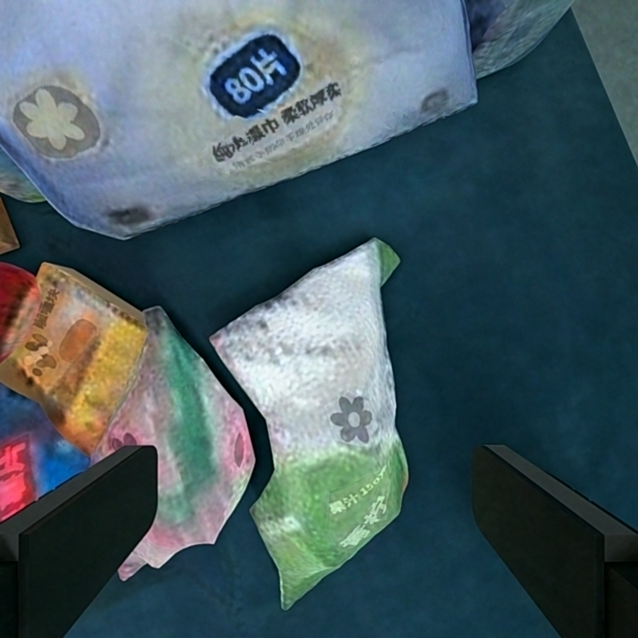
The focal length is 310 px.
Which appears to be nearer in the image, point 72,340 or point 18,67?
point 18,67

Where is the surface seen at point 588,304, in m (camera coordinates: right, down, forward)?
(0.168, -0.009, 0.193)

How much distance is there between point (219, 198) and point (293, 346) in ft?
0.26

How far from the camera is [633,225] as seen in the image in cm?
19.4

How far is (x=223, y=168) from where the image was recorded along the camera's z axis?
13.9cm

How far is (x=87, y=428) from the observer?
16.5 centimetres

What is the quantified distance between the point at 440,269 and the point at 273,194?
113mm

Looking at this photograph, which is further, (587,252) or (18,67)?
(587,252)

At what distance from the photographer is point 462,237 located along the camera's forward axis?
0.19 m

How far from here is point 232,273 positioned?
0.621ft

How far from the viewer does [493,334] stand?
0.628 feet

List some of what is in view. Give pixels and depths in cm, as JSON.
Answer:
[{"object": "white green snack bag", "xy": [319, 414], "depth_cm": 14.0}]

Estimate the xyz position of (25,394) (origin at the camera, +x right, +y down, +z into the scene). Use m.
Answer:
(-0.156, 0.040, 0.165)

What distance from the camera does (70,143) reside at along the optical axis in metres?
0.13

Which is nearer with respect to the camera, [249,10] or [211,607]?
[249,10]

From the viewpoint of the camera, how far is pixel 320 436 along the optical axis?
140mm

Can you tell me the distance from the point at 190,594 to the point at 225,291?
0.18 m

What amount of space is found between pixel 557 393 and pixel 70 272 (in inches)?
11.73
